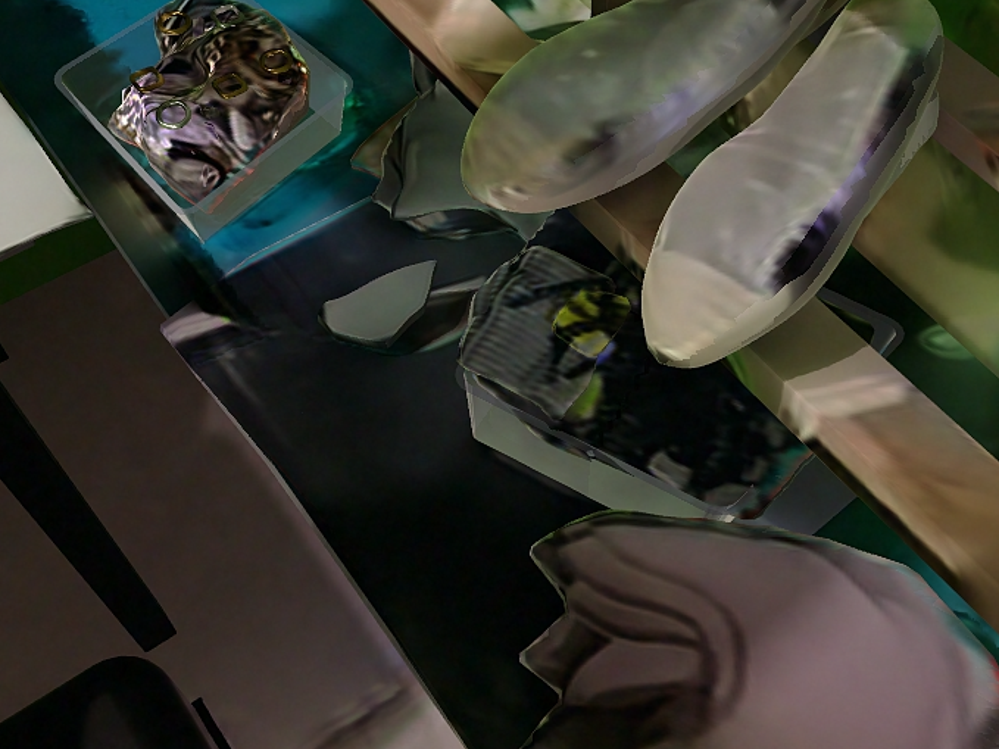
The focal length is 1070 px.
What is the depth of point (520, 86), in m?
0.42
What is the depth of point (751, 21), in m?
0.42
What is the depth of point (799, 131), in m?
0.40
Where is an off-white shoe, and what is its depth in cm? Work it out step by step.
Pixel: (776, 208)
Endpoints: (653, 354), (936, 13)
Size in the image = √((936 − 653)² + (354 − 13)²) = 443 px
Actual size ≈ 16.5 cm
Depth = focal length × actual size ÷ size in the image = 1070 × 16.5 ÷ 443 = 39.9 cm
